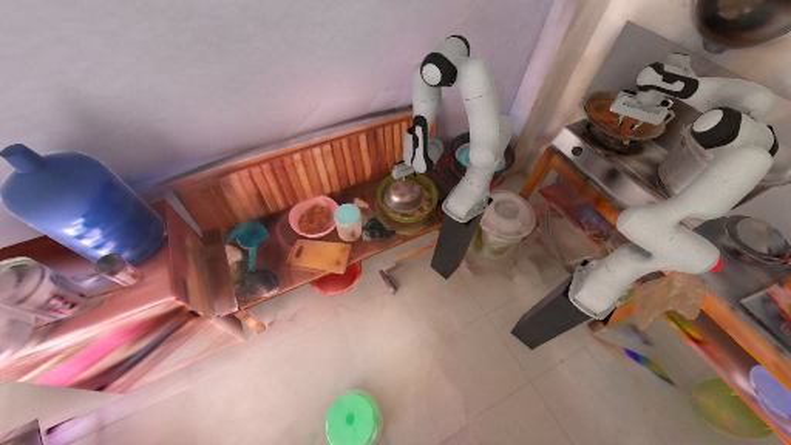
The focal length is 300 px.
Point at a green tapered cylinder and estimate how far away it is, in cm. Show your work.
Position in the image: (349, 413)
Endpoints: (326, 417), (381, 417)
Apparent size = 381 - 326 = 55 px
True size ≈ 26.0 cm
Distance = focal length · true size / apparent size = 300 · 26.0 / 55 = 141.8 cm
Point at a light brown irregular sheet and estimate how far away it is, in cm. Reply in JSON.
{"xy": [669, 288], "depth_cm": 126.6}
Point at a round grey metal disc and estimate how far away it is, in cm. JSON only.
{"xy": [759, 237], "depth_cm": 125.8}
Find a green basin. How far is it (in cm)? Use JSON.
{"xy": [422, 181], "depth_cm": 179.0}
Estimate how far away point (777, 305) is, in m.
1.046
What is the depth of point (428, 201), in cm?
172.6
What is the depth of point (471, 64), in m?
0.936
